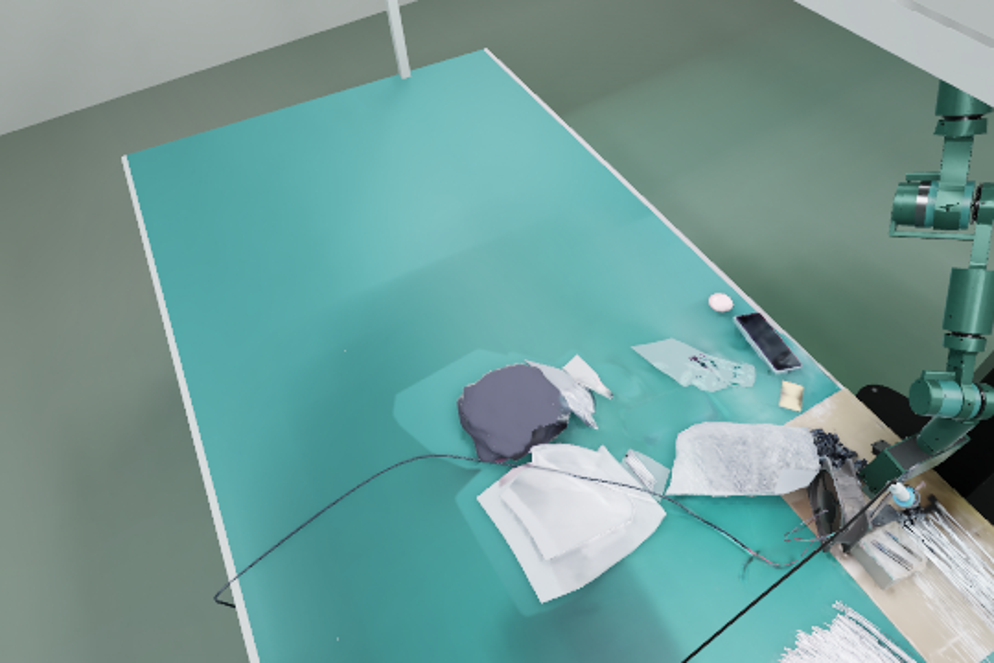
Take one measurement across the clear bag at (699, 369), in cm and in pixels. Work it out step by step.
Physical size ≈ 25.7 cm
Edge pixels: (631, 346), (750, 386)
Apparent size = sqrt((750 - 631)^2 + (386 - 346)^2) = 126 px
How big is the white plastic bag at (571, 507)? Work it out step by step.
Physical size ≈ 25.5 cm
Edge pixels: (512, 550), (624, 469)
Apparent size = sqrt((624 - 512)^2 + (550 - 469)^2) = 138 px
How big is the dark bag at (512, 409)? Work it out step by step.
Physical size ≈ 19.8 cm
Edge pixels: (469, 434), (555, 386)
Apparent size = sqrt((555 - 469)^2 + (434 - 386)^2) = 98 px
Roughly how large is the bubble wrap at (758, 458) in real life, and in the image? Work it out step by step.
Physical size ≈ 24.8 cm
Edge pixels: (675, 458), (818, 458)
Apparent size = 818 - 675 = 143 px
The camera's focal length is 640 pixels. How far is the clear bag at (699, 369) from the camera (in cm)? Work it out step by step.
Distance = focal length * physical size / apparent size = 640 * 25.7 / 126 = 130.5 cm
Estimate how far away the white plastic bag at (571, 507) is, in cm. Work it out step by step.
Distance = focal length * physical size / apparent size = 640 * 25.5 / 138 = 118.3 cm
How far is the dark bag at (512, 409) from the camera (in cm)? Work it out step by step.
Distance = focal length * physical size / apparent size = 640 * 19.8 / 98 = 129.3 cm
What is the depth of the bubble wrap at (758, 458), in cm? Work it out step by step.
Distance = focal length * physical size / apparent size = 640 * 24.8 / 143 = 111.0 cm
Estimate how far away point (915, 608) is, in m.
1.042
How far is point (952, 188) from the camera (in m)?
0.878
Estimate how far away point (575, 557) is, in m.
1.100
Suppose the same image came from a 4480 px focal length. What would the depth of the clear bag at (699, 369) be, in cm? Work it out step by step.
Distance = focal length * physical size / apparent size = 4480 * 25.7 / 126 = 913.8 cm
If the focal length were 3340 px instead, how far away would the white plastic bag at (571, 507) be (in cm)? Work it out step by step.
Distance = focal length * physical size / apparent size = 3340 * 25.5 / 138 = 617.2 cm
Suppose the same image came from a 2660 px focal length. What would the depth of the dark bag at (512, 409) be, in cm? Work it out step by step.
Distance = focal length * physical size / apparent size = 2660 * 19.8 / 98 = 537.4 cm
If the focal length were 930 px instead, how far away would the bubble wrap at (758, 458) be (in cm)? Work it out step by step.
Distance = focal length * physical size / apparent size = 930 * 24.8 / 143 = 161.3 cm
